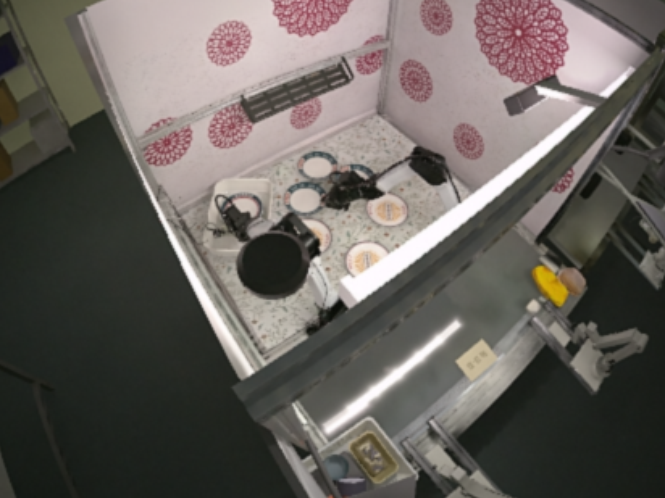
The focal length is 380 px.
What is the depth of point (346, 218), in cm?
151.8
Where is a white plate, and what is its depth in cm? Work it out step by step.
Pixel: (307, 194)
Edges: (284, 199), (320, 199)
Span in the image = 320 - 284 = 36 px
Physical span ~ 15.0 cm
Distance from the camera = focal length * physical span / span in the image = 380 * 15.0 / 36 = 158.3 cm
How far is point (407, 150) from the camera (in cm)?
174.2
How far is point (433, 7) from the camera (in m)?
1.298
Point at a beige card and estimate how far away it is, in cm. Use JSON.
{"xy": [481, 363], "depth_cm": 115.3}
